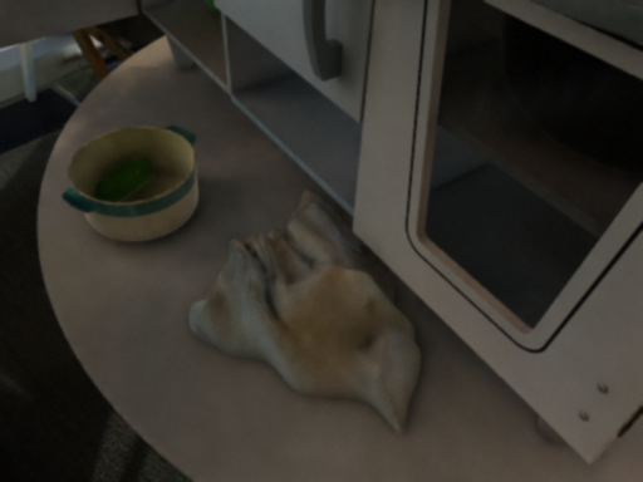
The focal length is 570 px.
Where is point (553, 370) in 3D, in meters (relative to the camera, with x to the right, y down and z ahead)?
(0.146, 0.082, 0.359)

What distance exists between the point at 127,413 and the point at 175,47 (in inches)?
21.09

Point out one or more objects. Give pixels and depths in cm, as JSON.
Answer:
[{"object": "cloth", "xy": [344, 310], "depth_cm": 46.9}, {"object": "green toy vegetable", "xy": [123, 182], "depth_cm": 59.8}]

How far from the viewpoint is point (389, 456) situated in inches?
17.13

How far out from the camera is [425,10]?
1.081ft

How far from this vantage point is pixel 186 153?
615mm

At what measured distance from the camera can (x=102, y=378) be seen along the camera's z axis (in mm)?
472

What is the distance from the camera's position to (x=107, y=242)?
1.902 feet

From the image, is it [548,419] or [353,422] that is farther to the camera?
[353,422]

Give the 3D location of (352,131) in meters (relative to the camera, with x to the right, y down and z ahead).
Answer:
(0.032, -0.115, 0.597)

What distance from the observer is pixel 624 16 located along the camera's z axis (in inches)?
8.42

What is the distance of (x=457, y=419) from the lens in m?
0.46

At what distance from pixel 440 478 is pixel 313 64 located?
320 millimetres

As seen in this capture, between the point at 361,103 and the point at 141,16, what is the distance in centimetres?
143.1

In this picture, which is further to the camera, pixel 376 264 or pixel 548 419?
pixel 376 264

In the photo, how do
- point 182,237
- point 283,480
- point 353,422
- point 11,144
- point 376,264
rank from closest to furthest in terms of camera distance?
point 283,480 → point 353,422 → point 376,264 → point 182,237 → point 11,144

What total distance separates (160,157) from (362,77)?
0.32m

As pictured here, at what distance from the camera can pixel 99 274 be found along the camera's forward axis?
0.55 metres
